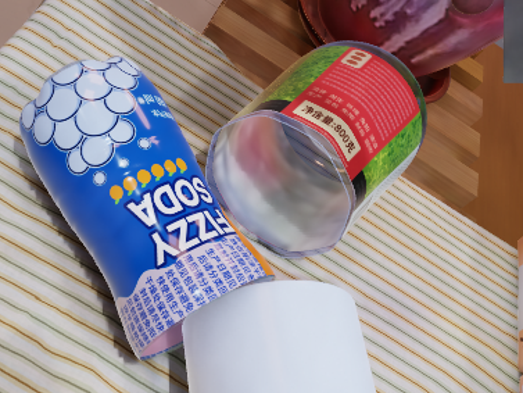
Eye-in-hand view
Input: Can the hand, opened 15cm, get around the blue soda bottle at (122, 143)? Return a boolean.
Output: True
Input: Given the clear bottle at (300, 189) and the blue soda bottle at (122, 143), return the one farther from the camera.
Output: The clear bottle.
